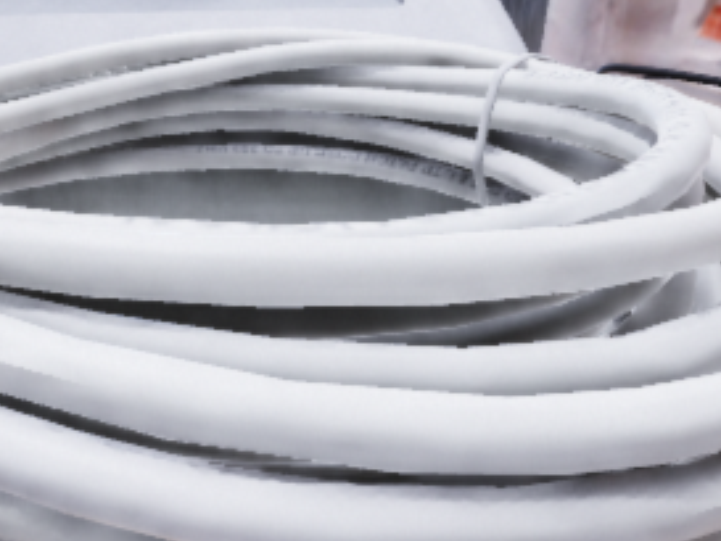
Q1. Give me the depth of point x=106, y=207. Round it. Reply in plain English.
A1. About 0.18 metres from the camera.

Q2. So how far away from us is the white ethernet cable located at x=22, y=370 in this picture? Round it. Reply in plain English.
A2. The depth is 0.05 metres.

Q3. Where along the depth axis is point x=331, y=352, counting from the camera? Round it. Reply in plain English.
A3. I'd say 0.06 metres.

